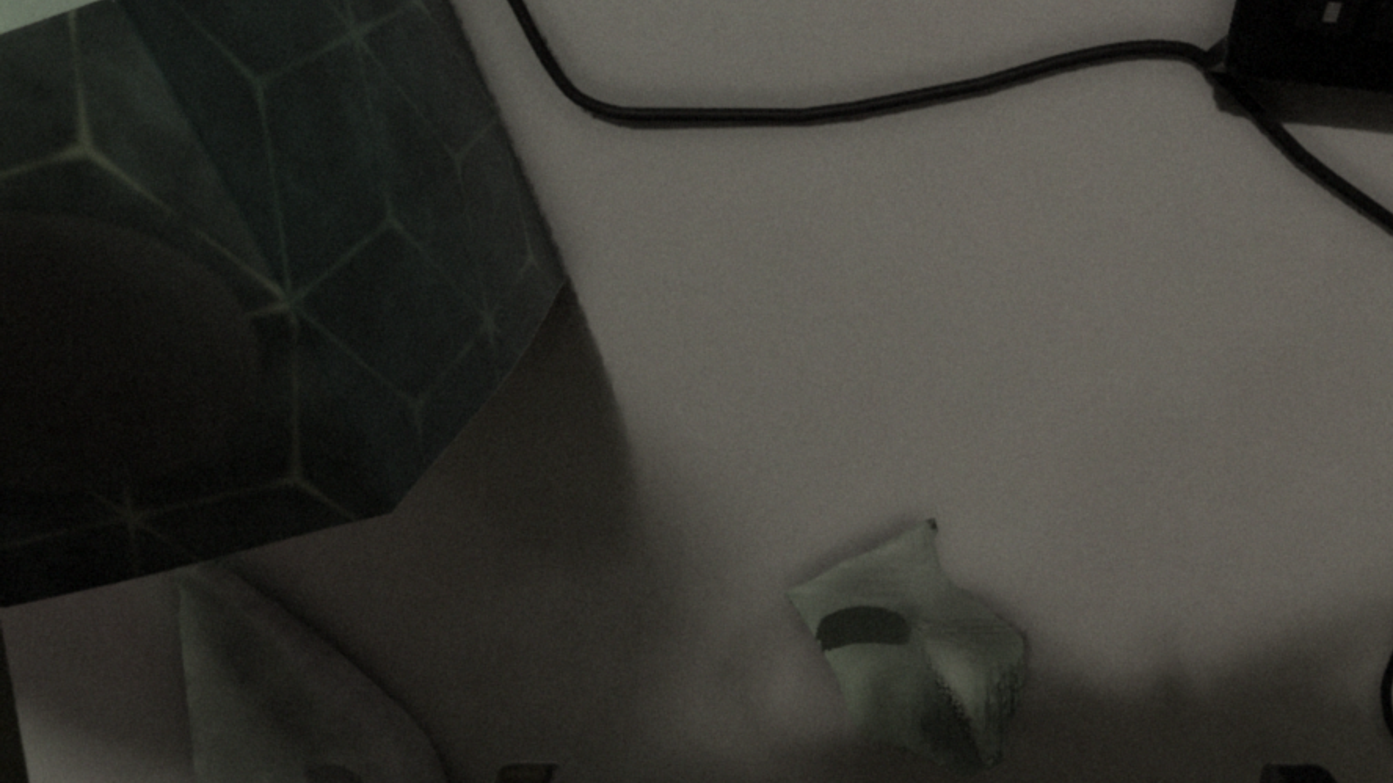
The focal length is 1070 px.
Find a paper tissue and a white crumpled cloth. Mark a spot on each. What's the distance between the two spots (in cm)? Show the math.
Paper tissue: at (904, 651), depth: about 39.9 cm
White crumpled cloth: at (298, 705), depth: about 41.7 cm
Offset in the image plane: about 23.5 cm
Depth offset = 41.7 - 39.9 = 1.8 cm
Straight-line distance = sqrt(offset in the image plane^2 + depth offset^2) = sqrt(23.5^2 + 1.8^2) = 23.6 cm
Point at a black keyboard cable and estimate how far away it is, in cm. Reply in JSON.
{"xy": [742, 113], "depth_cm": 30.2}
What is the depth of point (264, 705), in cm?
41.3
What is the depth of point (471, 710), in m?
0.441
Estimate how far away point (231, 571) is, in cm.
40.9
